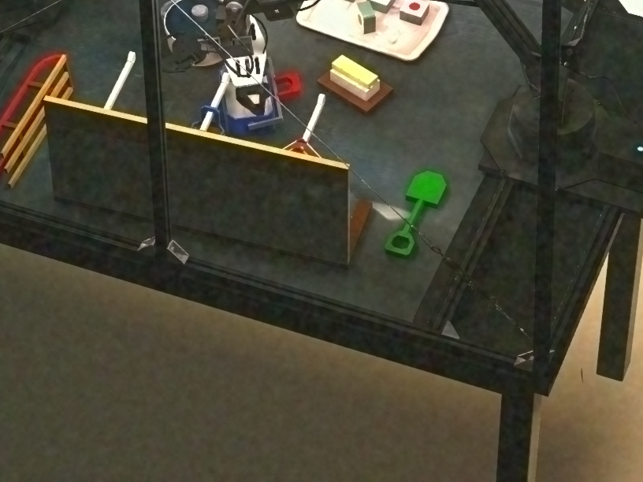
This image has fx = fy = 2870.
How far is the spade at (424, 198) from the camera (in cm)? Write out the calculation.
Physical span ≈ 5.4 cm
Opposite edges: (406, 192), (438, 204)
Apparent span = sqrt((438 - 406)^2 + (204 - 192)^2) = 34 px
Distance from the camera = focal length * physical span / apparent span = 2870 * 5.4 / 34 = 455.8 cm
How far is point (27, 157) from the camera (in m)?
4.44
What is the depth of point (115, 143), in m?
4.25
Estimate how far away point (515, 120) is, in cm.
438.5
